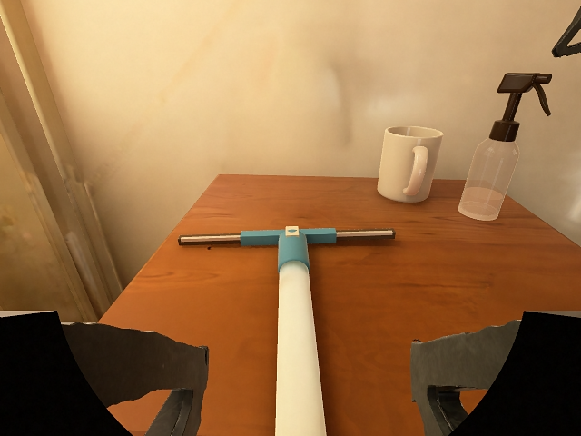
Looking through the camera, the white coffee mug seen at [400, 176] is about 441 mm away.
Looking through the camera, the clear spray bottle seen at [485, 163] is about 381 mm away.
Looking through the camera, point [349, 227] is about 392 mm away.
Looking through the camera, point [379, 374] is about 209 mm away.
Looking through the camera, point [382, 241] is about 362 mm away.
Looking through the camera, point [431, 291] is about 285 mm away.
